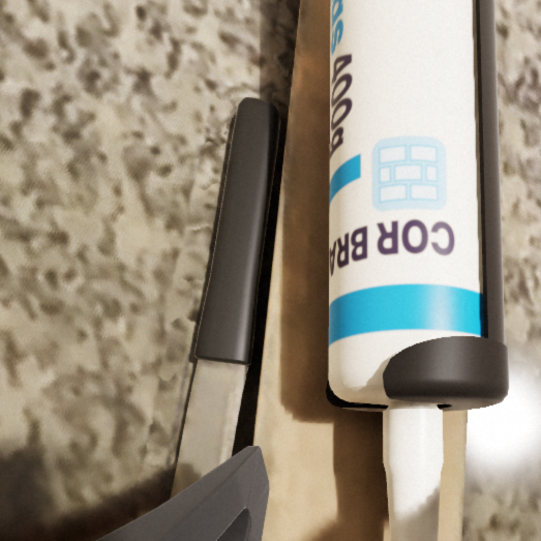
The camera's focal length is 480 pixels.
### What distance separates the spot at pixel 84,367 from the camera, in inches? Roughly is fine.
The spot at pixel 84,367 lies at roughly 7 inches from the camera.

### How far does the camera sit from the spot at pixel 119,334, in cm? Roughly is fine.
The distance between the lens and the spot at pixel 119,334 is 19 centimeters.

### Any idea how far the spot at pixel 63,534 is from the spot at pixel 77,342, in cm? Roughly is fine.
The segment joining the spot at pixel 63,534 and the spot at pixel 77,342 has a length of 6 centimeters.

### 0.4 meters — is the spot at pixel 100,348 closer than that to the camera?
yes

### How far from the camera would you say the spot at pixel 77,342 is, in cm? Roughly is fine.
The z-distance from the camera to the spot at pixel 77,342 is 19 centimeters.

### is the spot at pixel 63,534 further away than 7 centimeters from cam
yes

